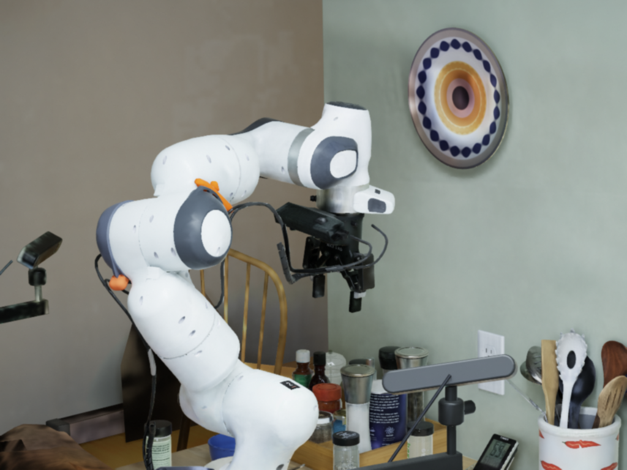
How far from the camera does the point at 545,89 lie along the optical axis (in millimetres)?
3735

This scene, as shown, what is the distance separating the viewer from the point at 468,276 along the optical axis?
3965mm

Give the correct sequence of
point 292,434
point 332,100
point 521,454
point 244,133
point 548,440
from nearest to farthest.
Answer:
point 292,434, point 244,133, point 548,440, point 521,454, point 332,100

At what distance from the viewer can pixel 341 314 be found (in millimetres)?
4275

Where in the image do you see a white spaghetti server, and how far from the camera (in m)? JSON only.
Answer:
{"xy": [567, 377], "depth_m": 3.752}

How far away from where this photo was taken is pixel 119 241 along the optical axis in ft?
10.234

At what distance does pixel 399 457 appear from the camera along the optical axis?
3966 mm

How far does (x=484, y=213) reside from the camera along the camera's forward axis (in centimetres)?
390.5

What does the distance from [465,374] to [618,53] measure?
3.373 ft

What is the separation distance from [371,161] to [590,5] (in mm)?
667

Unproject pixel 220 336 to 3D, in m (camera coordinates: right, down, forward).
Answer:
(-0.138, 0.150, 3.152)

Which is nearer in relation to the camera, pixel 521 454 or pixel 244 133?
pixel 244 133

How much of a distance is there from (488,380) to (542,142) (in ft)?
3.567

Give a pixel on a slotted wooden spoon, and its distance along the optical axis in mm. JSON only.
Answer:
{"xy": [611, 394], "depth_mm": 3602}

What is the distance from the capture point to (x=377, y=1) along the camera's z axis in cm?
404.0

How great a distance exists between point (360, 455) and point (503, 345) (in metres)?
0.330

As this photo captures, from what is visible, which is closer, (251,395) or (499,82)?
(251,395)

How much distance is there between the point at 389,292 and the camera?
414.8 centimetres

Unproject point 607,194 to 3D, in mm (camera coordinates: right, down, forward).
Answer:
(504, -70, 3660)
